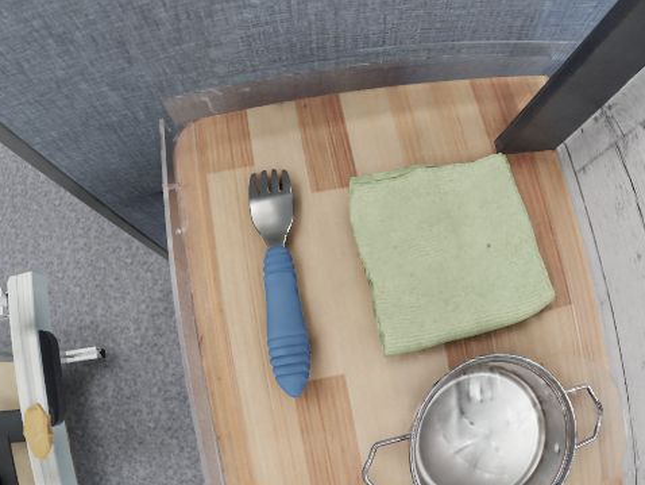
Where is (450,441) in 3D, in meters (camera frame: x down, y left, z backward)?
(0.112, -0.073, -0.248)

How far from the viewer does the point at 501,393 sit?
0.255 metres

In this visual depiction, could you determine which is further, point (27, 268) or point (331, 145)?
point (27, 268)

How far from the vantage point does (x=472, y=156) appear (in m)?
0.292

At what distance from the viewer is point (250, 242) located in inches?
10.90

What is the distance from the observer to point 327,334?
0.265 m

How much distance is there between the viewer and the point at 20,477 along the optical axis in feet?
2.276

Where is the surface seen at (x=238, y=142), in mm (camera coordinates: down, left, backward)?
(-63, 53, -292)

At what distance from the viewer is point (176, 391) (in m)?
0.826

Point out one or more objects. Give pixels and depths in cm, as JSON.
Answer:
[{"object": "silver pot", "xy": [493, 469], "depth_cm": 24.4}, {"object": "green cloth", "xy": [479, 243], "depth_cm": 26.8}, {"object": "blue-handled utensil", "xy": [289, 315], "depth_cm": 25.5}]

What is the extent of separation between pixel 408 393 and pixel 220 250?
13.6 cm

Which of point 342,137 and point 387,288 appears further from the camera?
point 342,137

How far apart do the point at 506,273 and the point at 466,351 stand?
5.1 cm

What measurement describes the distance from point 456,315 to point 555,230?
0.092m

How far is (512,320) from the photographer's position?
0.842ft

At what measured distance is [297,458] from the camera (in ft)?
0.812

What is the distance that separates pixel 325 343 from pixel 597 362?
17.3 cm
